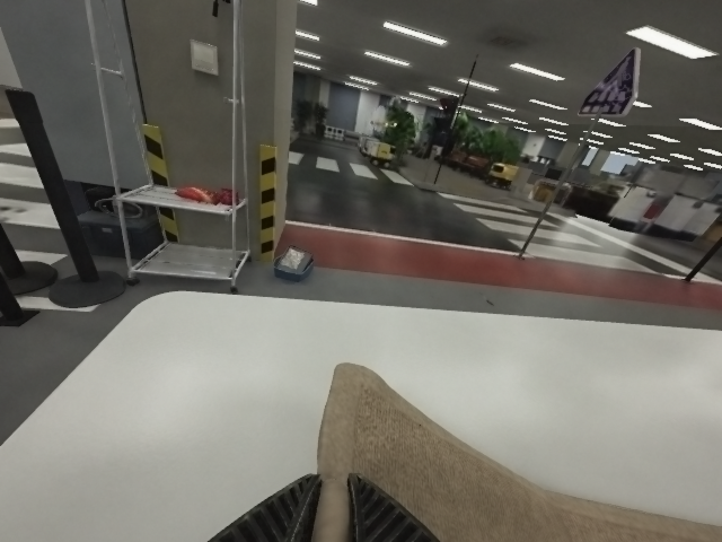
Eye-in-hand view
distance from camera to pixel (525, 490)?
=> Roughly 17.3cm.
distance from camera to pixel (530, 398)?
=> Roughly 28.3cm.
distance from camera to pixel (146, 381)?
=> Roughly 21.9cm.
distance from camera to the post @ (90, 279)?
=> Roughly 134.1cm.
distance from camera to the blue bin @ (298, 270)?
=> Roughly 182.4cm.
